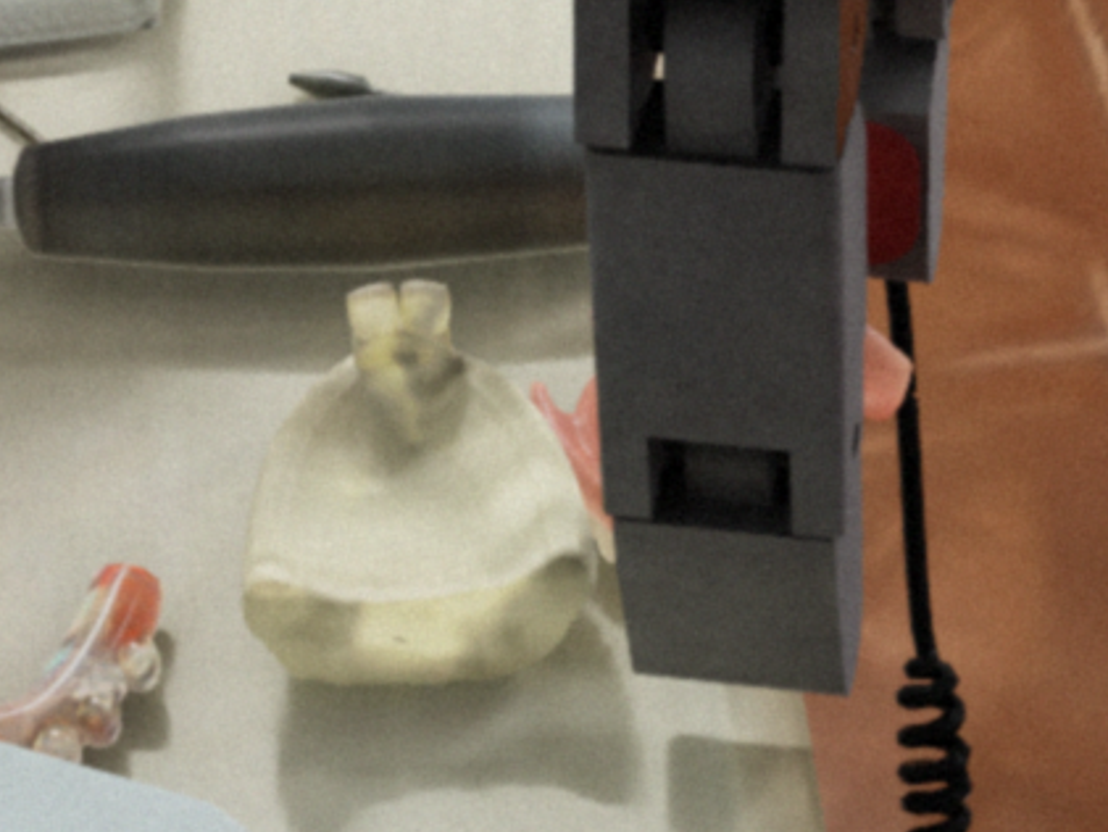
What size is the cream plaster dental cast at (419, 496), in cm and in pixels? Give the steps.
Physical size ≈ 6.6 cm
Edge pixels: (419, 282), (419, 684)
Size in the image = 684 − 282 = 402 px
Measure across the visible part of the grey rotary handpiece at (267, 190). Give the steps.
Physical size ≈ 2.8 cm
Edge pixels: (259, 108), (276, 270)
Size in the image = √((276 − 259)² + (270 − 108)²) = 163 px
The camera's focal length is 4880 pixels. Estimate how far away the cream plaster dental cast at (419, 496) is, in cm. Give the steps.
Depth = focal length × physical size ÷ size in the image = 4880 × 6.6 ÷ 402 = 80.1 cm
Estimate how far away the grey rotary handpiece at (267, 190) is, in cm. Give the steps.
Depth = focal length × physical size ÷ size in the image = 4880 × 2.8 ÷ 163 = 83.8 cm
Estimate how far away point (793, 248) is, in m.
0.689
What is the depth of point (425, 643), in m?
0.778
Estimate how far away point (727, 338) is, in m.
0.703
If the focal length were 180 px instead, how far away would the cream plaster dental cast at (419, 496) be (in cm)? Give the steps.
Depth = focal length × physical size ÷ size in the image = 180 × 6.6 ÷ 402 = 3.0 cm
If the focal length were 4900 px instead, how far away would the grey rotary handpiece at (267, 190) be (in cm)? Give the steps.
Depth = focal length × physical size ÷ size in the image = 4900 × 2.8 ÷ 163 = 84.2 cm
